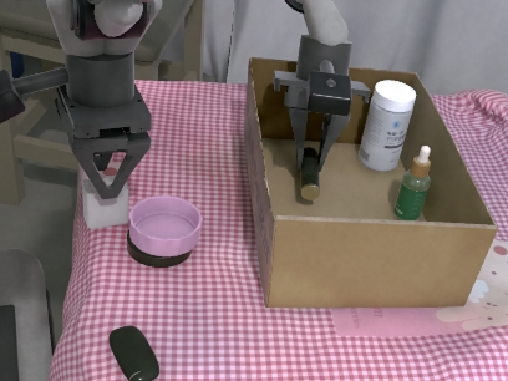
how far away is the white supplement bottle located at (386, 152) from the green dropper bottle located at (406, 206) -> 94 millimeters.
Let's figure out how wide the purple round dish located at (153, 223) is. -> 66 millimeters.
